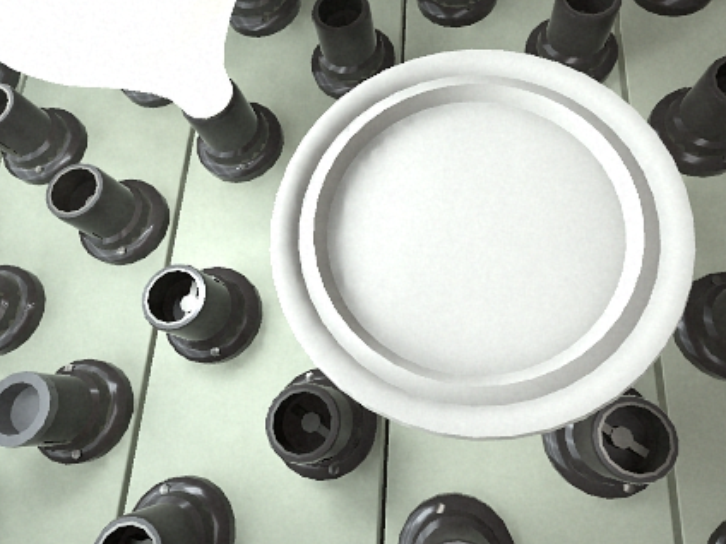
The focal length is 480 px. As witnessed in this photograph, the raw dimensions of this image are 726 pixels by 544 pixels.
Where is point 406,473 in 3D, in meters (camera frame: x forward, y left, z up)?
(0.258, -0.024, -0.109)

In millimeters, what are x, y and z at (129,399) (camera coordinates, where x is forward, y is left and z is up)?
(290, 137, -75)

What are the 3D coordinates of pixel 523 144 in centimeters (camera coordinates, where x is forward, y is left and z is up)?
(14.7, -5.0, 4.0)

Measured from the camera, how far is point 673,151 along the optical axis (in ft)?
0.905

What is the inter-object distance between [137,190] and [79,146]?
0.245 feet

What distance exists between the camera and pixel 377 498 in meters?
0.256

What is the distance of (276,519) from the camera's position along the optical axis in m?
0.262

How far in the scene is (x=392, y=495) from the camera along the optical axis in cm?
25.5

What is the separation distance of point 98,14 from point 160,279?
4.95 inches

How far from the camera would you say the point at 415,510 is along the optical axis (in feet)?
0.804

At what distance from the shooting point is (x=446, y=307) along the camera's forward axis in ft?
0.445

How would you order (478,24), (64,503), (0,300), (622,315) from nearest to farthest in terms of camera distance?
(622,315) < (64,503) < (0,300) < (478,24)

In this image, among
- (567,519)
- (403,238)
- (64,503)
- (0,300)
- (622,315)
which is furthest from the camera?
(0,300)

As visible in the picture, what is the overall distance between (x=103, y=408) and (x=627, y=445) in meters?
0.276

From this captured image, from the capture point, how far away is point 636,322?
0.123 m

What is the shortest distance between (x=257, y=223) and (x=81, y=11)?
0.148 meters

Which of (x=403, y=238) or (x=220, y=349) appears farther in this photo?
(x=220, y=349)

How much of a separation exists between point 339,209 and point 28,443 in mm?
213

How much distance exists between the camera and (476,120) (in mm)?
152

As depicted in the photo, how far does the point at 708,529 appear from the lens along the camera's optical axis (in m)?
0.227

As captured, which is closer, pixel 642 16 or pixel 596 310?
pixel 596 310

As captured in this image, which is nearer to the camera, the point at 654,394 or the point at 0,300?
the point at 654,394

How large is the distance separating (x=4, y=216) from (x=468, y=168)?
1.146ft
